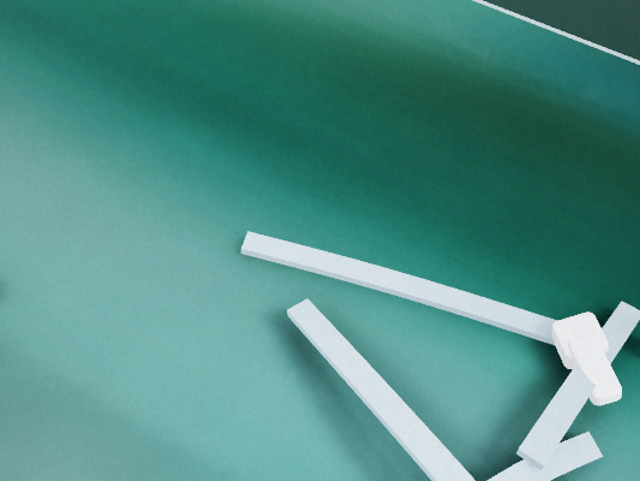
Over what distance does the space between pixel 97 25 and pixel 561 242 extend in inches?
5.29

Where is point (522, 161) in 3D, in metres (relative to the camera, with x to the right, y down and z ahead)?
(0.051, -0.020, 0.172)

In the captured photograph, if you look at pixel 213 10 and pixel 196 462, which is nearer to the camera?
pixel 196 462

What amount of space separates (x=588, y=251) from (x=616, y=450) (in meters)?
0.047

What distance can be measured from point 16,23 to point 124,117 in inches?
1.93

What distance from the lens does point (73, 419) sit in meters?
0.120

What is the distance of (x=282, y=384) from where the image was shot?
12.8cm

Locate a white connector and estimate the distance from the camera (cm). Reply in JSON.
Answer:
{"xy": [596, 354], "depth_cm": 12.8}

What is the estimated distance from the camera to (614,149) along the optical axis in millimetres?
178

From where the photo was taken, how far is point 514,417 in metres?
0.128

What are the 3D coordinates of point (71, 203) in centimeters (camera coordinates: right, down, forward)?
(-5.4, -0.8, 15.0)

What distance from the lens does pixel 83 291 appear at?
13.6 centimetres

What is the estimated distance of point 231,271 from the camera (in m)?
0.142

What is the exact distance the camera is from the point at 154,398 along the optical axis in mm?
123

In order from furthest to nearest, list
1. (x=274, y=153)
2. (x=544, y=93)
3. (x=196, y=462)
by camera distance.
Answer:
(x=544, y=93) → (x=274, y=153) → (x=196, y=462)

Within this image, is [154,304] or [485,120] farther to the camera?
[485,120]

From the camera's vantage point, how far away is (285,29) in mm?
197

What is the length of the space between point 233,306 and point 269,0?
0.109 m
